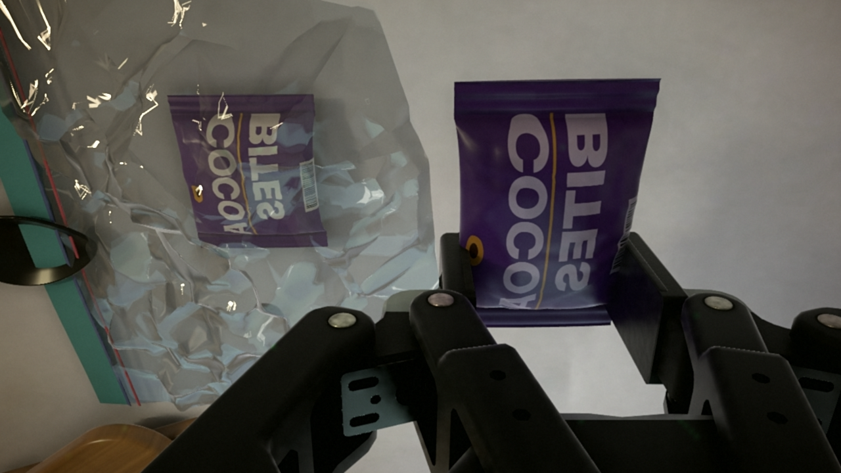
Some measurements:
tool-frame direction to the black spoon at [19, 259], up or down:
Down
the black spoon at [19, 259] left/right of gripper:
Left
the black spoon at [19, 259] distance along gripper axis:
0.067m
